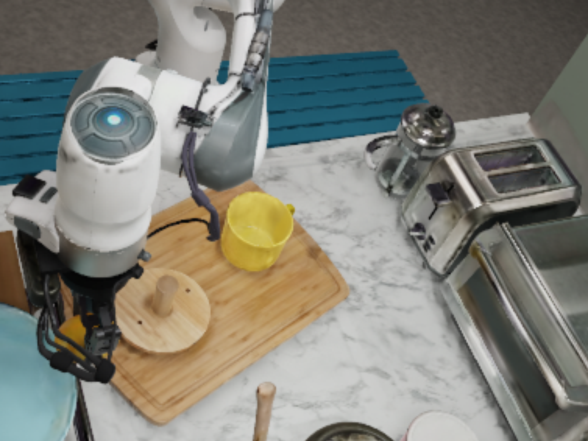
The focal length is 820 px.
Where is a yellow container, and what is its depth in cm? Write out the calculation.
Pixel: (255, 215)
Edge pixels: (237, 267), (271, 194)
Span in the image = √((271 - 237)² + (267 - 194)²) = 81 px
Physical span ≈ 13.0 cm
Depth = focal length · physical span / span in the image = 820 · 13.0 / 81 = 131.6 cm
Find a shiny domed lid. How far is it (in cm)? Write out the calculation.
Pixel: (421, 127)
Edge pixels: (400, 126), (453, 126)
Span in the image = 453 - 400 = 53 px
Physical span ≈ 9.3 cm
Depth = focal length · physical span / span in the image = 820 · 9.3 / 53 = 143.9 cm
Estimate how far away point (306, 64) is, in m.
1.833
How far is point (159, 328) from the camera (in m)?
1.193
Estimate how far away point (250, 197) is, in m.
1.332
